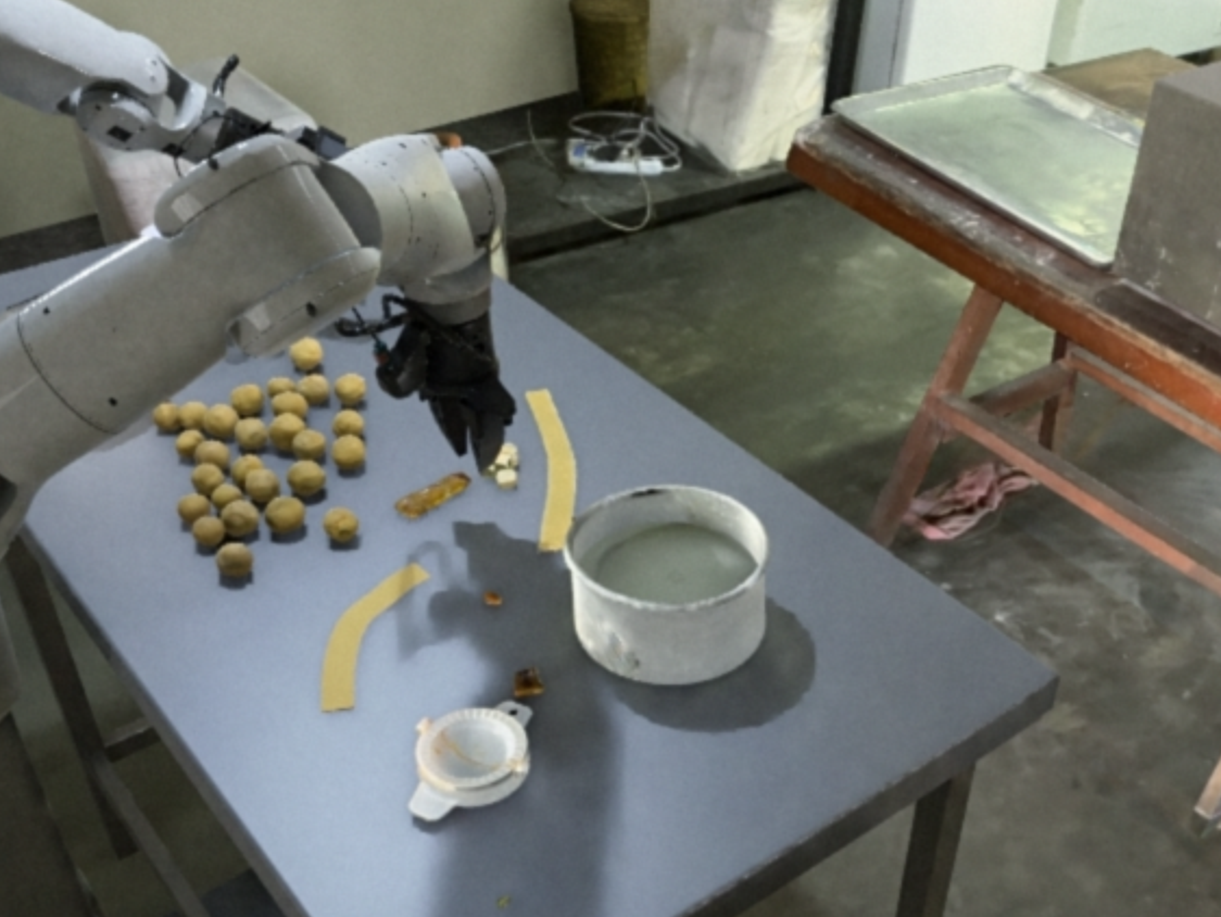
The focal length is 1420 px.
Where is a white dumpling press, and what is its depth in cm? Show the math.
Pixel: (455, 757)
Edge pixels: (417, 759), (529, 764)
Apparent span = √((529 − 417)² + (764 − 759)²) = 112 px
True span ≈ 9.0 cm
Depth = focal length × true span / apparent span = 1420 × 9.0 / 112 = 114.1 cm
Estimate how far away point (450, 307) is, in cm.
120.8
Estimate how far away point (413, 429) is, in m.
1.525
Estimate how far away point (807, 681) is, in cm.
124.5
